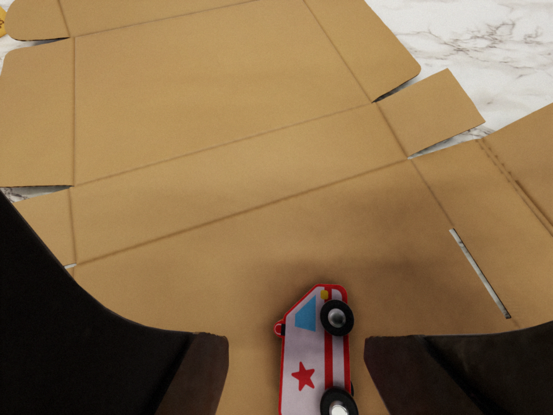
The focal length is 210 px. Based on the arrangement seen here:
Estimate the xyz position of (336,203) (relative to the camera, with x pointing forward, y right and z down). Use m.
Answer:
(0.155, 0.045, -0.003)

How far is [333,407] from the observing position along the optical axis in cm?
9.0

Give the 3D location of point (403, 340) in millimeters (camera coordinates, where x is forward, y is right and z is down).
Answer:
(65, 40, 42)

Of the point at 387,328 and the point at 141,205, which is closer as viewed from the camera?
the point at 387,328

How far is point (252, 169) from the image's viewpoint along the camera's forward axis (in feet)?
0.533

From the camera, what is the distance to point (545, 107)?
0.503 ft

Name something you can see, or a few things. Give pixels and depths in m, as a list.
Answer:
- red toy car (316, 325): 0.108 m

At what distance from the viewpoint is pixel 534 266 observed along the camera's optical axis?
0.138 meters

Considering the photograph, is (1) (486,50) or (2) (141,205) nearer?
(2) (141,205)

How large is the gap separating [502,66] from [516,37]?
0.052m

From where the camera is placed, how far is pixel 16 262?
0.067 ft

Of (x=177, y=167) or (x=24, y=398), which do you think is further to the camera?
(x=177, y=167)

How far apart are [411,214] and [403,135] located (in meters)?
0.067

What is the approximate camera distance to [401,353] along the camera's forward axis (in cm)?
6.6

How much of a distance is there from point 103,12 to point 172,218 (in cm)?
25.1

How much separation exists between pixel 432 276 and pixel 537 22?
321 millimetres

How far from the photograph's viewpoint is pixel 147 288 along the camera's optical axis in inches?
5.36

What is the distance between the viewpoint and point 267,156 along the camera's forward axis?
0.165 meters
